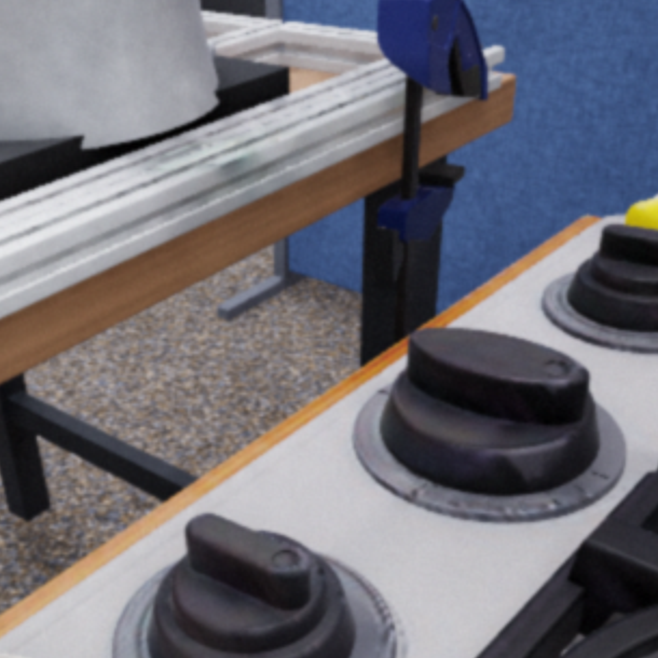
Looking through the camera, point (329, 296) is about 153.1 cm away.
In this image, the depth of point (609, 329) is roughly 26.0 cm.
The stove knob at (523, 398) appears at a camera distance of 19.9 cm.
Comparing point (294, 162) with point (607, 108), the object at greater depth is point (607, 108).
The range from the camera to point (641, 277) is 25.8 cm.
